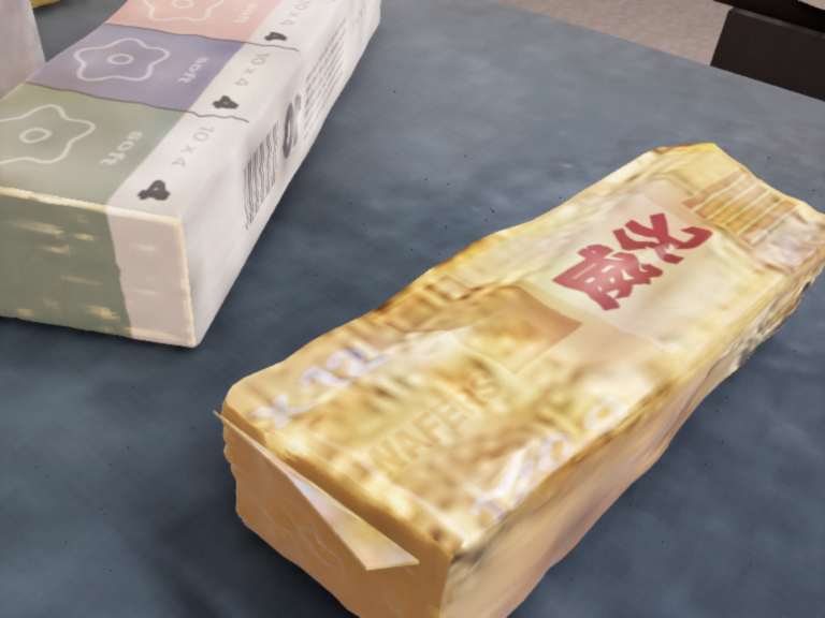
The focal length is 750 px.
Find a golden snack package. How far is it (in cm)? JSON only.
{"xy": [486, 415], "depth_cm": 14.9}
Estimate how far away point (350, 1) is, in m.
0.334
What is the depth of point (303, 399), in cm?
15.0
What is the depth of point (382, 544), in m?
0.126
